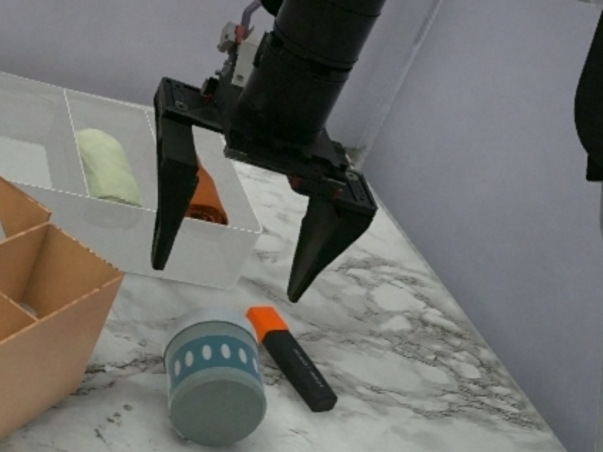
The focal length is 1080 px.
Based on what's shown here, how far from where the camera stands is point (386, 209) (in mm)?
1124

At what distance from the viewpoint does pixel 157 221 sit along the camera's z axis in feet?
2.276

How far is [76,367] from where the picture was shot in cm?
66.5

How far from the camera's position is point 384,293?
3.175 feet

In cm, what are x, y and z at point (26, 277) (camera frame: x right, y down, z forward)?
(-17.1, 3.2, 67.9)

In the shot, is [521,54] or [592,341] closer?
[592,341]

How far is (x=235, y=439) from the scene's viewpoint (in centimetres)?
69.1

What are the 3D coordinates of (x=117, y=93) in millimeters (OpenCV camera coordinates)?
(-183, -132, 1080)

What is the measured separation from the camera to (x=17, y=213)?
0.670 meters

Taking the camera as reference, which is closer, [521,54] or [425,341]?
[425,341]

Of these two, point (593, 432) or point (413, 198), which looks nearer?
point (593, 432)

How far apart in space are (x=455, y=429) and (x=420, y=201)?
0.353 m

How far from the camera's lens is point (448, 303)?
1003 mm

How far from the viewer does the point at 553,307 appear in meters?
0.958

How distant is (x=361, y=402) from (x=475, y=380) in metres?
0.140

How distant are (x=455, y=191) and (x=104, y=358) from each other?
47.5cm
